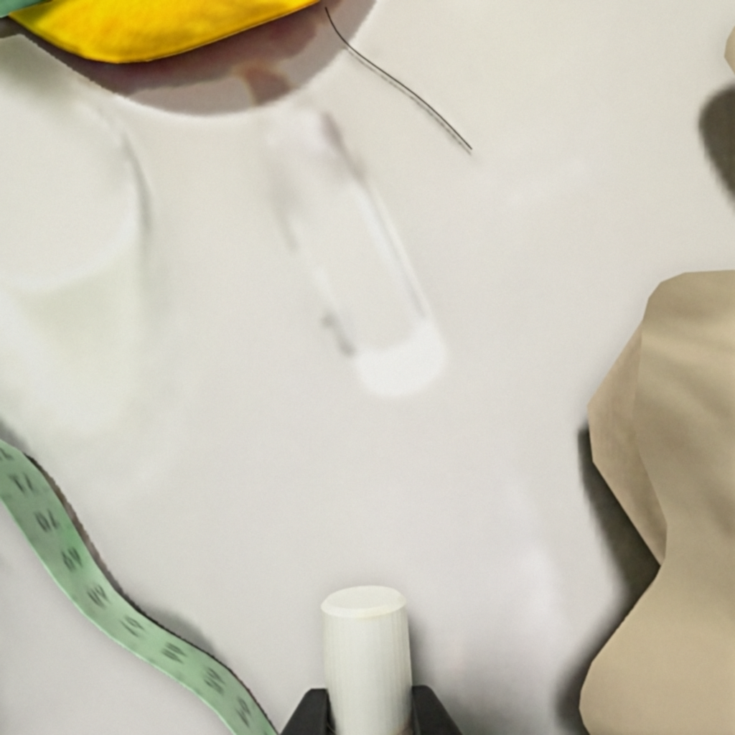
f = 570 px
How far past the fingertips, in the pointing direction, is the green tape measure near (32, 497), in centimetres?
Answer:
Estimated 3.4cm.
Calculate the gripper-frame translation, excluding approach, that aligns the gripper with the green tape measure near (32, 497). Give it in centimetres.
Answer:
I'd say 7.1cm left and 2.4cm up.
